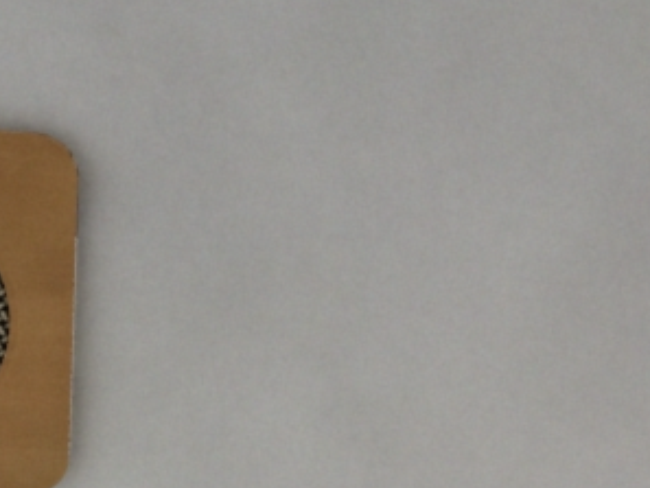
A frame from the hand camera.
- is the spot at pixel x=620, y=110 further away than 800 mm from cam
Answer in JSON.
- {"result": false}
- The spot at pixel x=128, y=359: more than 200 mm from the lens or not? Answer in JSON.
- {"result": true}
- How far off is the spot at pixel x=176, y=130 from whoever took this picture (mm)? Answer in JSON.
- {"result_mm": 355}
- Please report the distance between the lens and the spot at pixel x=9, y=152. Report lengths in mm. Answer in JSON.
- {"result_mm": 341}
